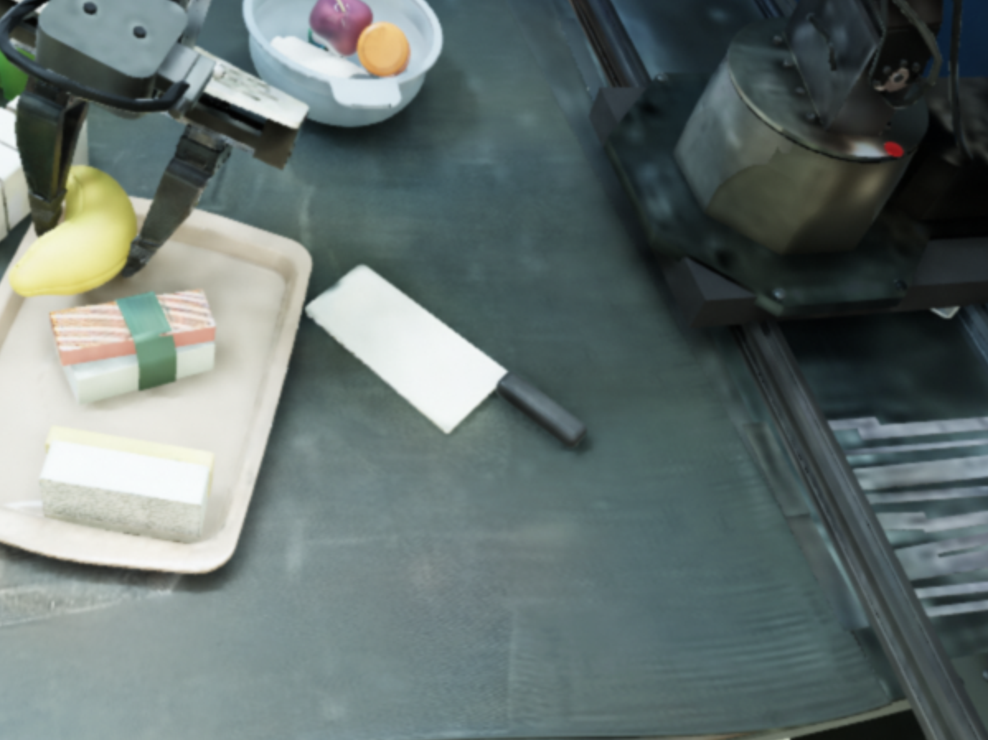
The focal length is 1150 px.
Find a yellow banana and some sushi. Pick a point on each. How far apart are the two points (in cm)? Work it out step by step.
Yellow banana: at (93, 205), depth ≈ 57.5 cm
Sushi: at (152, 356), depth ≈ 56.4 cm
Offset across the image ≈ 8.4 cm
Depth offset = 57.5 - 56.4 = 1.1 cm
Distance = √(offset across the image² + depth offset²) = √(8.4² + 1.1²) = 8.5 cm
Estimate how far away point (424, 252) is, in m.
0.684
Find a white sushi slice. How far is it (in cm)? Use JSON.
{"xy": [15, 205], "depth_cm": 61.7}
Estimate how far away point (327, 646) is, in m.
0.527
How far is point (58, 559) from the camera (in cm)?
52.3
